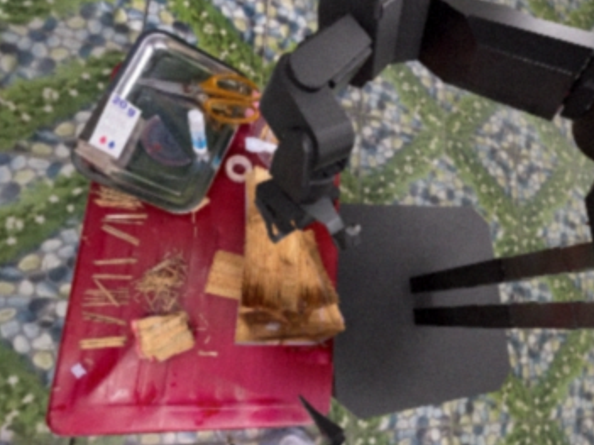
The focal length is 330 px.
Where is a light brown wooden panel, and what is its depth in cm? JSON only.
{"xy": [224, 264], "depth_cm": 58.0}
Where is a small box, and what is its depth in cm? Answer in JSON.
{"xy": [115, 137], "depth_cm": 53.1}
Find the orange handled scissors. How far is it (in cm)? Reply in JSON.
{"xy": [176, 88], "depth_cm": 59.0}
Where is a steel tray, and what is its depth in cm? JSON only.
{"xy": [181, 188], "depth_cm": 57.7}
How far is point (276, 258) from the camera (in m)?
0.603
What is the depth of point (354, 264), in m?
0.939
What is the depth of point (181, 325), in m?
0.529
